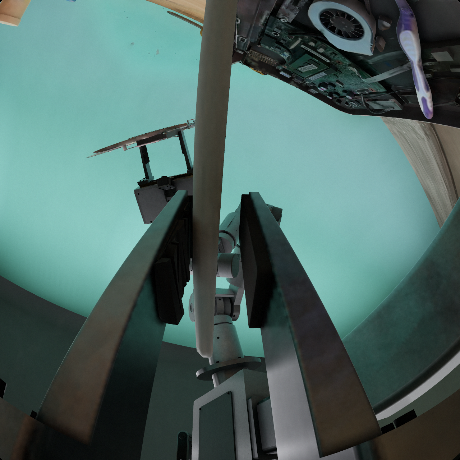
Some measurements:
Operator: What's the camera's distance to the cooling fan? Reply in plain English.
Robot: Estimated at 81 mm.
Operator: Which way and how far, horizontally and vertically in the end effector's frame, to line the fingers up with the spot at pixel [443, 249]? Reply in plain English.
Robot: It's 303 mm right and 84 mm down.
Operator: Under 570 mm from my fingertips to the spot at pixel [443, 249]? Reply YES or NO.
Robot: YES
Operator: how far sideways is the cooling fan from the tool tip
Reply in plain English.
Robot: 72 mm right.
